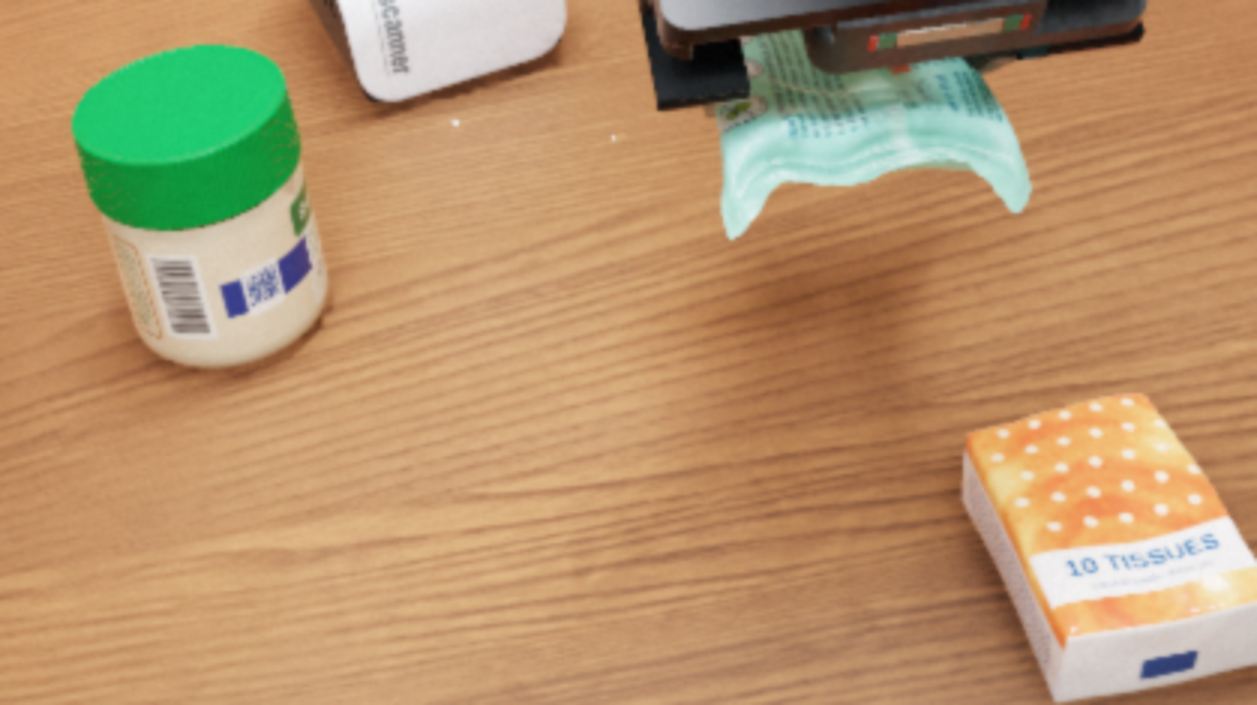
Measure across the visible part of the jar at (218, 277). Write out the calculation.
True size: about 6.2 cm
Opposite edges: (129, 302), (320, 250)
Size in the image = sqrt((320 - 129)^2 + (302 - 250)^2) = 198 px
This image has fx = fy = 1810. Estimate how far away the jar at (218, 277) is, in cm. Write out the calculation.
Distance from the camera = focal length * true size / size in the image = 1810 * 6.2 / 198 = 56.7 cm
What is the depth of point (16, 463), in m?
0.554
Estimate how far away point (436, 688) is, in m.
0.462
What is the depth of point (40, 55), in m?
0.760
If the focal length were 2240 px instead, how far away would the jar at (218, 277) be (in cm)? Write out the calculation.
Distance from the camera = focal length * true size / size in the image = 2240 * 6.2 / 198 = 70.1 cm
